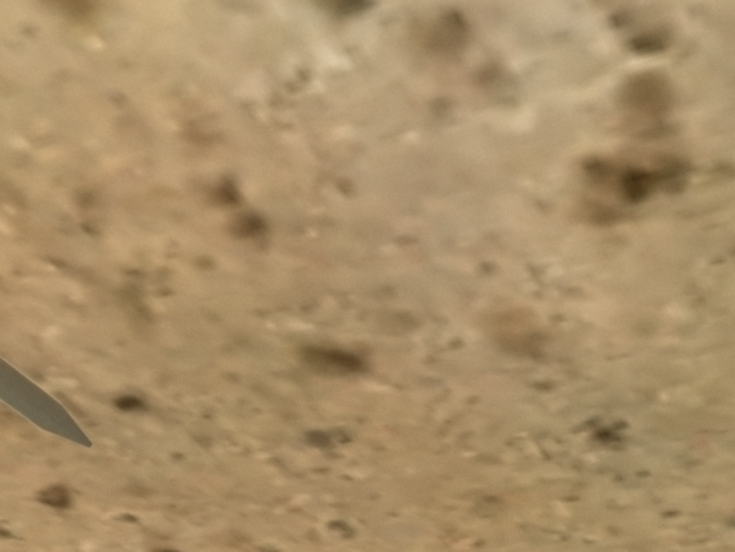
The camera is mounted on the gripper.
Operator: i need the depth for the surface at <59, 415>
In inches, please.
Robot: 6.3 in
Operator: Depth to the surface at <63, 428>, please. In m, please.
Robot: 0.161 m
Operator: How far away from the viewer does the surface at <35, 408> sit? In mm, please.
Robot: 158 mm
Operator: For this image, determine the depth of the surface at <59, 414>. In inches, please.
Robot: 6.3 in
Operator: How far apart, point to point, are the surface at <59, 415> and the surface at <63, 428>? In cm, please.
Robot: 0.2 cm
